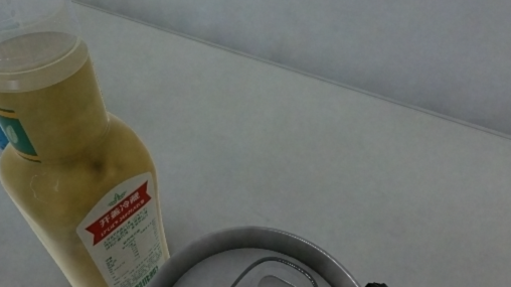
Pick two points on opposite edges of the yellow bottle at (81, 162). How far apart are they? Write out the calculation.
Physical span ≈ 6.2 cm
Edges: (13, 201), (135, 132)
Apparent span = sqrt((135 - 13)^2 + (201 - 132)^2) = 140 px
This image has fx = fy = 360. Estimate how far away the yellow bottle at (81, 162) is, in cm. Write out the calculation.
Distance = focal length * physical span / apparent span = 360 * 6.2 / 140 = 15.9 cm
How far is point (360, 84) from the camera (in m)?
0.415
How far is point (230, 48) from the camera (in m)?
0.479
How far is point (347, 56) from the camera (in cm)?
40.2
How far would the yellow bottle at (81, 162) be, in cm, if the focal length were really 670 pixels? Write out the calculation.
Distance = focal length * physical span / apparent span = 670 * 6.2 / 140 = 29.7 cm
